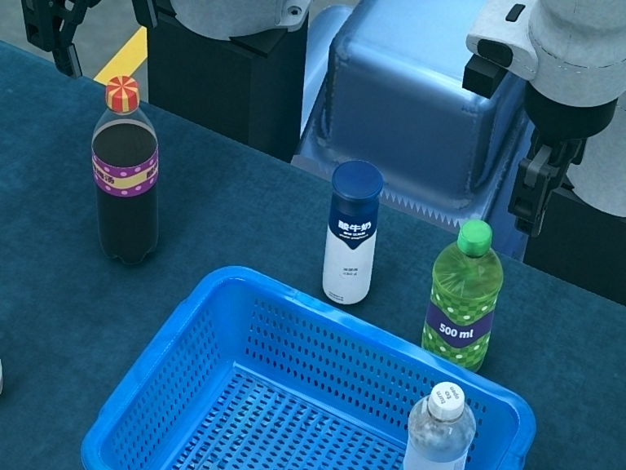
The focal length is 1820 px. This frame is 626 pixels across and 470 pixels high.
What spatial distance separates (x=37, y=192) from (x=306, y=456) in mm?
426

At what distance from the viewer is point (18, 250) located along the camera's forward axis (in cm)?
187.6

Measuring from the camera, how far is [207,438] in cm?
174.4

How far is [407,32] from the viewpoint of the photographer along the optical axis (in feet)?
6.759

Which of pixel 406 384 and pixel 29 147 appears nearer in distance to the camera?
pixel 406 384

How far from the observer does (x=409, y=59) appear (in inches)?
80.13

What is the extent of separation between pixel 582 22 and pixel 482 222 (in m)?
0.355

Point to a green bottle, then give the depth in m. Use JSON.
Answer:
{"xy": [458, 308], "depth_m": 1.706}

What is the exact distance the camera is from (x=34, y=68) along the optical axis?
2.037 metres

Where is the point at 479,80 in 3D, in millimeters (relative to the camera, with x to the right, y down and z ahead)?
(132, -123, 1449)

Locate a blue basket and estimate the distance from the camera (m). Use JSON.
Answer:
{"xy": [229, 325], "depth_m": 1.774}

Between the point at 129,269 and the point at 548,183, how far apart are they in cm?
53.5

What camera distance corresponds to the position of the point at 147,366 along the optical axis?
1.677m

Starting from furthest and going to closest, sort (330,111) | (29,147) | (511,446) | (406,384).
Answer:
(330,111), (29,147), (406,384), (511,446)

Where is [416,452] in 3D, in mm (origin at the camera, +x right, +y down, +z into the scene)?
(93, 194, 1627)

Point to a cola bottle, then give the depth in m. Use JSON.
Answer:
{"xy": [135, 164], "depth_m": 1.741}

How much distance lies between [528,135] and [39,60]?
57.8 centimetres

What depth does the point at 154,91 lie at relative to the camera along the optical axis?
2200 mm

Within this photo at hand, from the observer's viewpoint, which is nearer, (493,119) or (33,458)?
(33,458)

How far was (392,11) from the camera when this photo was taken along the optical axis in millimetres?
2079
